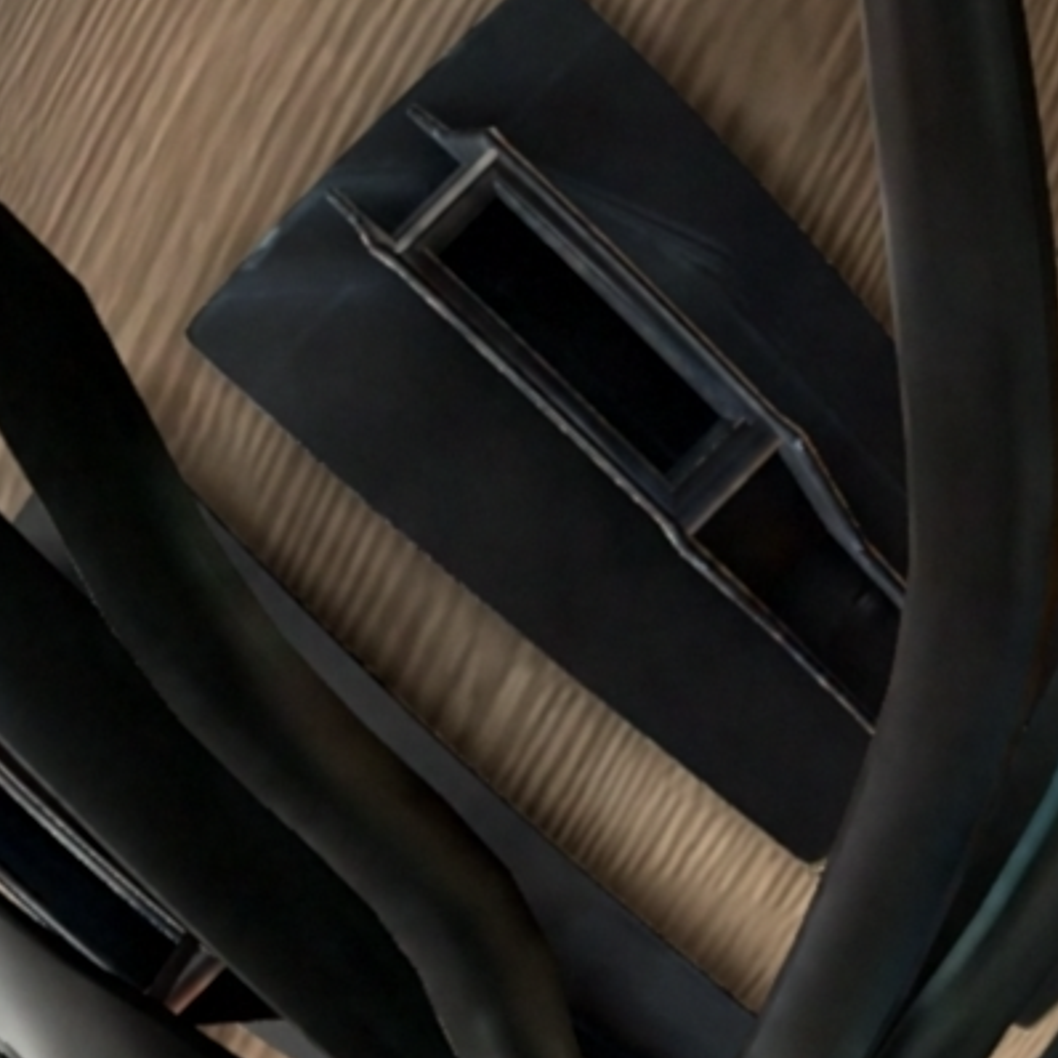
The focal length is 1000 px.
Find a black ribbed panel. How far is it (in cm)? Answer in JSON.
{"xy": [713, 487], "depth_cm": 15.8}
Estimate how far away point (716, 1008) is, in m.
0.237
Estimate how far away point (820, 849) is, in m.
0.235
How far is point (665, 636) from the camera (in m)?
0.225
